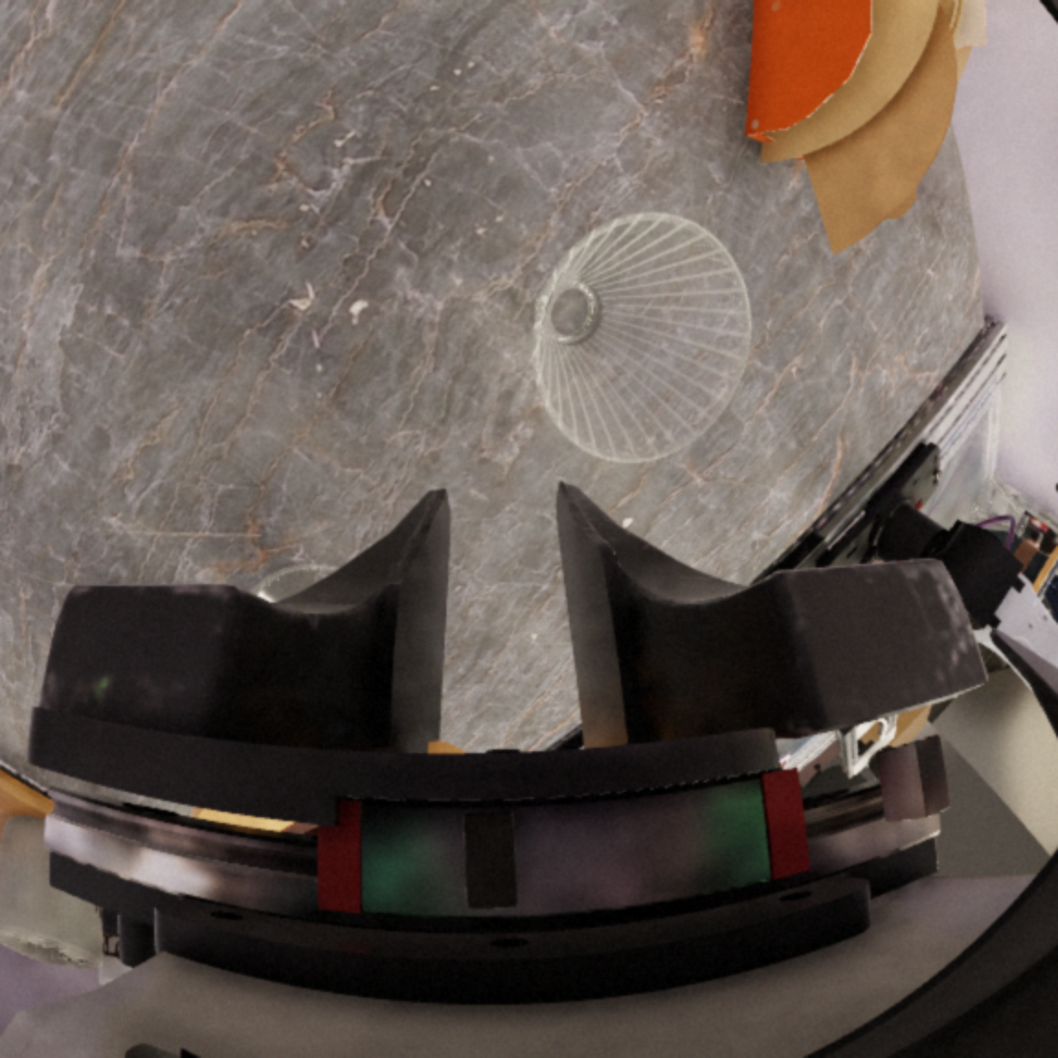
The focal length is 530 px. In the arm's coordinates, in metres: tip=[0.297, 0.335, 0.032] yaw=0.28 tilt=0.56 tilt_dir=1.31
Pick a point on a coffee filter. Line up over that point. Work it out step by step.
Coffee filter: pixel (886, 144)
Going straight down, the gripper lands at: (421, 377)
Error right in the image ≈ 0.204 m
Error up in the image ≈ 0.129 m
Image right, in the arm's axes = (cos(yaw), sin(yaw)) = (cos(0.28), sin(0.28)) = (0.961, 0.276)
Image up, in the arm's axes = (-sin(yaw), cos(yaw)) = (-0.276, 0.961)
Move = error right * image right + error up * image up = 0.204 * (0.961, 0.276) + 0.129 * (-0.276, 0.961) = (0.160, 0.180) m
Target = tip + move = (0.297, 0.335) + (0.160, 0.180) = (0.457, 0.515) m
Length of the move = sqrt(0.160^2 + 0.180^2) = 0.241 m
Lined up before the move (within 0.02 m)? 0.241 >= 0.02, so no
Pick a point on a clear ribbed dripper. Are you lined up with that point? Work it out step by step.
Clear ribbed dripper: pixel (641, 318)
Going straight down, the gripper lands at: (421, 377)
Error right in the image ≈ 0.096 m
Error up in the image ≈ 0.026 m
Image right, in the arm's axes = (cos(yaw), sin(yaw)) = (cos(0.28), sin(0.28)) = (0.961, 0.276)
Image up, in the arm's axes = (-sin(yaw), cos(yaw)) = (-0.276, 0.961)
Move = error right * image right + error up * image up = 0.096 * (0.961, 0.276) + 0.026 * (-0.276, 0.961) = (0.085, 0.051) m
Target = tip + move = (0.297, 0.335) + (0.085, 0.051) = (0.382, 0.386) m
Length of the move = sqrt(0.085^2 + 0.051^2) = 0.099 m
Lined up (within 0.02 m)? 0.099 >= 0.02, so no
